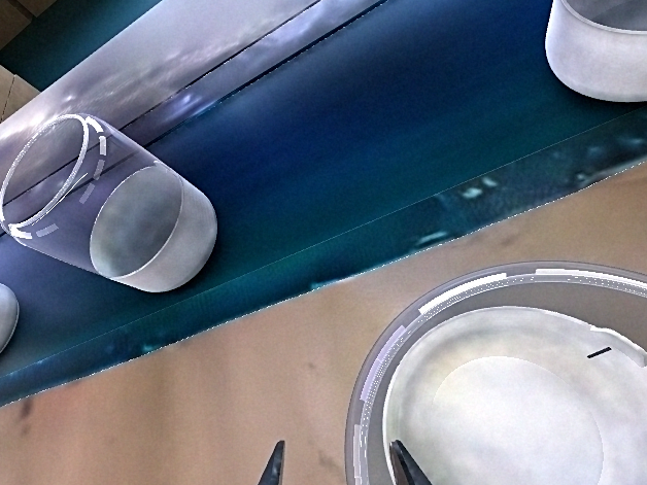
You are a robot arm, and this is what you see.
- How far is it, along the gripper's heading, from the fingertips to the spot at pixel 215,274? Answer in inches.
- About 13.5 in.
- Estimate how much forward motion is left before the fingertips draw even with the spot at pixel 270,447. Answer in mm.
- Close to 174 mm.
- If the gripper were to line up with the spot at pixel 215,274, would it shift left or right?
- Left, judging by the image.
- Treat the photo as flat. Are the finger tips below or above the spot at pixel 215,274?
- The finger tips appear below the spot at pixel 215,274 in the photo.
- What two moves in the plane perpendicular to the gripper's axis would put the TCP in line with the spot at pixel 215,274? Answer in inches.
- Move 5.6 in to the left and 1.7 in down.
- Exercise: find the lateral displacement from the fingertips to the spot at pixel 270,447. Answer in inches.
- Best guess: 2.0 in to the left.
